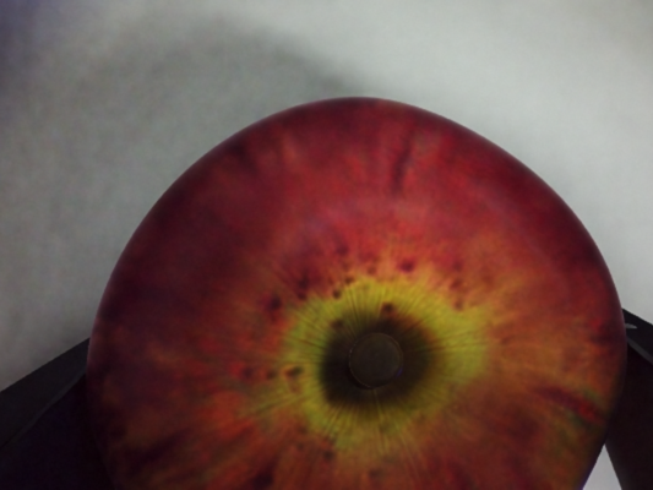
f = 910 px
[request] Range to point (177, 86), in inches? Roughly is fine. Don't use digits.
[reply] eight inches
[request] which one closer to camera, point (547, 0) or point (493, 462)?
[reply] point (493, 462)
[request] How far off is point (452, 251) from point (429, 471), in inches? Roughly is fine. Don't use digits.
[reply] one inch
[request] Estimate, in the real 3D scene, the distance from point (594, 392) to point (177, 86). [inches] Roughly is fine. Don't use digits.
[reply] five inches
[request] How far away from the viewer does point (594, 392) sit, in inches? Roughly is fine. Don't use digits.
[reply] four inches
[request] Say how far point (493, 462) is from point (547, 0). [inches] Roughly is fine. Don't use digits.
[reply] five inches
